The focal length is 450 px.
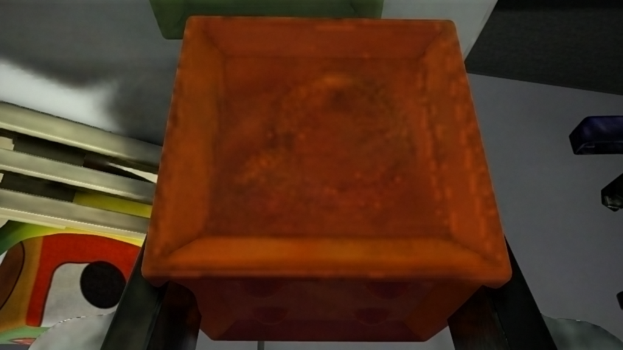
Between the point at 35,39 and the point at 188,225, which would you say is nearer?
the point at 188,225

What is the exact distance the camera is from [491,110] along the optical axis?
1.232 m

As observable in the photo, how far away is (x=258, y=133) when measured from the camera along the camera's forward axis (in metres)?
0.080

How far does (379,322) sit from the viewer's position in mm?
96

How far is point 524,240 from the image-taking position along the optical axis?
104.7 centimetres

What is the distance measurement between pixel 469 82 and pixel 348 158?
1.297 meters

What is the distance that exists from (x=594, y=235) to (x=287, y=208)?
125.5 centimetres

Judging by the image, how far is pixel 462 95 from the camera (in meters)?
0.080

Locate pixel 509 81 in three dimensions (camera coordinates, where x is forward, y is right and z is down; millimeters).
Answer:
(1309, 580, -275)

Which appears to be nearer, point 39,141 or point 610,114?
point 39,141

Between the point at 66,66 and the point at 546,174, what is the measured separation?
1.207m

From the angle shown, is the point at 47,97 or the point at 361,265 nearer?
the point at 361,265

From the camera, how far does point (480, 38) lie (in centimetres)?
118.7

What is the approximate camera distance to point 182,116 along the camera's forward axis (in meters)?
0.077

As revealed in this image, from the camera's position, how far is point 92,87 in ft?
0.679

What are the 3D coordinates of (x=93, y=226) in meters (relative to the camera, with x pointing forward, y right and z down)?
(0.214, -0.104, 0.025)

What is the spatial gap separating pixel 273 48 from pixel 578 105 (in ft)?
4.871
